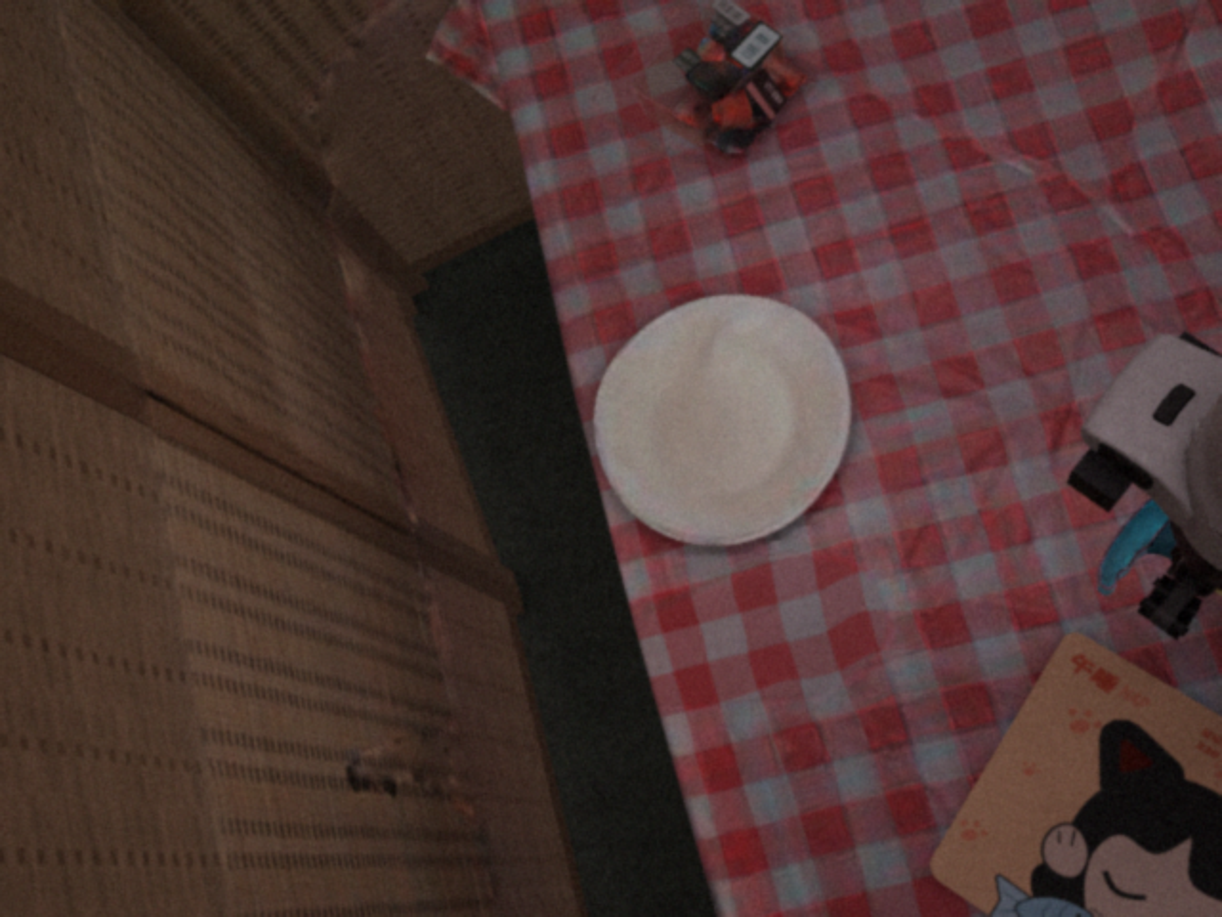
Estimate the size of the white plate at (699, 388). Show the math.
Physical size ≈ 20.5 cm
Opposite edges: (607, 478), (841, 361)
Size in the image = sqrt((841 - 607)^2 + (478 - 361)^2) = 262 px
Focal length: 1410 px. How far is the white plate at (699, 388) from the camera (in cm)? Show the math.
Distance from the camera = focal length * physical size / size in the image = 1410 * 20.5 / 262 = 110.3 cm
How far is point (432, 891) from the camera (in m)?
1.268
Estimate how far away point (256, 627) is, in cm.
110.2
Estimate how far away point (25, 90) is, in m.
1.076
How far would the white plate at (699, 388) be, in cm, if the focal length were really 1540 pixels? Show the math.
Distance from the camera = focal length * physical size / size in the image = 1540 * 20.5 / 262 = 120.5 cm
